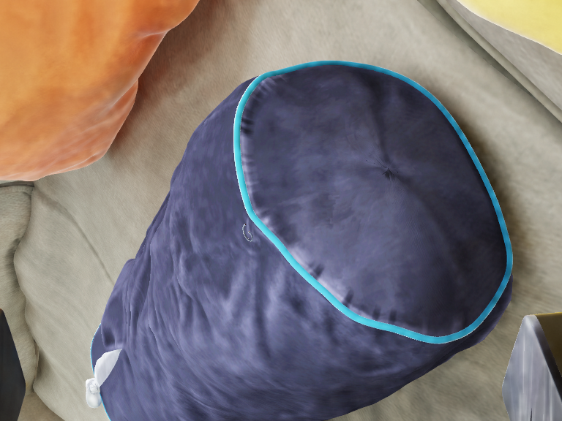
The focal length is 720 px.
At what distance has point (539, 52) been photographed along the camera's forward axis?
0.326m

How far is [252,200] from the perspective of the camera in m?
0.333

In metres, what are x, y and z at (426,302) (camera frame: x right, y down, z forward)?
(0.066, 0.042, 0.325)

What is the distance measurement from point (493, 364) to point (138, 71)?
0.317 m

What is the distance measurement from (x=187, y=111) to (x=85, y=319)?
1.616 ft

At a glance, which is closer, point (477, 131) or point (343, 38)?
point (477, 131)

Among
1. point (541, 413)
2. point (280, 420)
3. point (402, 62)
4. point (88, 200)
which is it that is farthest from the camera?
point (88, 200)

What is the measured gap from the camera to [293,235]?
1.068 ft

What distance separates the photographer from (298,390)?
0.381 m

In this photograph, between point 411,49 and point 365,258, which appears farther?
point 411,49

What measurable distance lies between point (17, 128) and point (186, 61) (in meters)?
0.144

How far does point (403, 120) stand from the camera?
345 mm

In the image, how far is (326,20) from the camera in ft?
1.392

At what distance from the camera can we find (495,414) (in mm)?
469

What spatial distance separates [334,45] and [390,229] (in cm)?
14.6

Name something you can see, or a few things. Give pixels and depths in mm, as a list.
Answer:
- dark blue bolster pillow (294, 243): 325 mm

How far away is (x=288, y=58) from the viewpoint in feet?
1.514

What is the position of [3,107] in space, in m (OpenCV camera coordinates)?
(-0.190, -0.071, 0.491)
